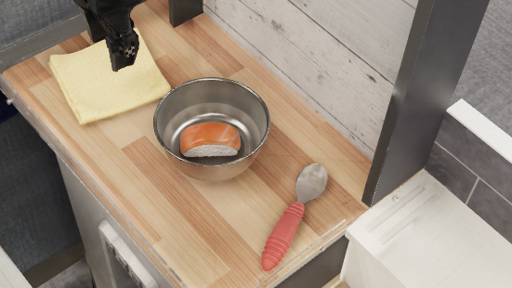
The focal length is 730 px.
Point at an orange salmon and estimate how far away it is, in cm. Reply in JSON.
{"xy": [198, 141], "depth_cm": 73.9}
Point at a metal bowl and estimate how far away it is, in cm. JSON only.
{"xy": [240, 104], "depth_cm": 77.8}
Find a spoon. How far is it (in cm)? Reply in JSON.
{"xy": [282, 241], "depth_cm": 69.4}
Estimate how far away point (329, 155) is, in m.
0.78
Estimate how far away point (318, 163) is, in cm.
76.8
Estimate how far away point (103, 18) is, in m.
0.68
